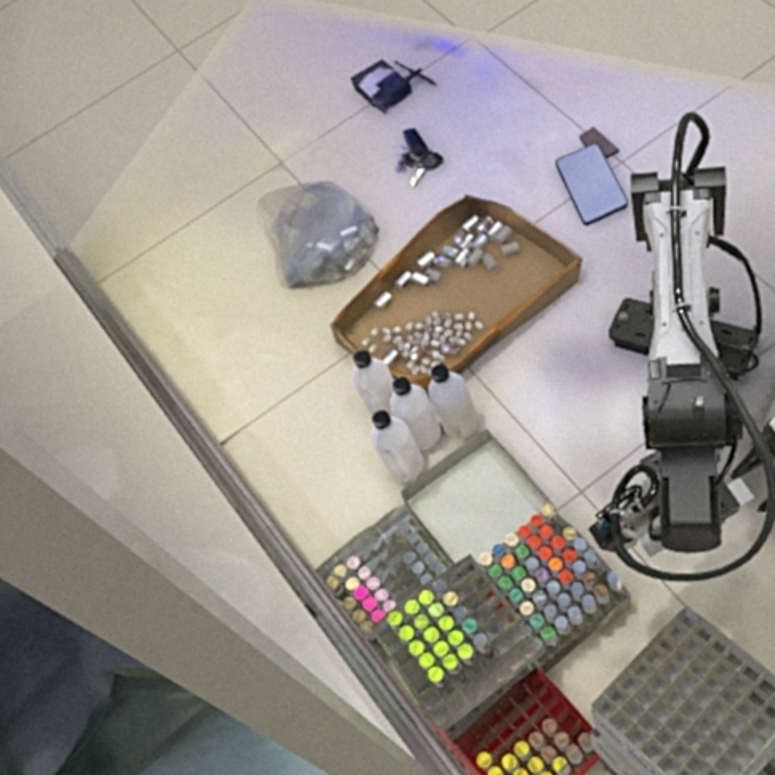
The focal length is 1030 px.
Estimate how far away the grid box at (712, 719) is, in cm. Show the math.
Real size ~ 14.9 cm
Edges: (638, 653), (755, 758)
Size in pixels = sqrt((755 - 638)**2 + (758 - 653)**2) = 157 px
Depth = focal length * real size / size in pixels = 1030 * 14.9 / 157 = 97.8 cm
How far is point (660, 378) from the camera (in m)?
0.931
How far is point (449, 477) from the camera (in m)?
1.414
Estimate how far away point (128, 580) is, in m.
0.368
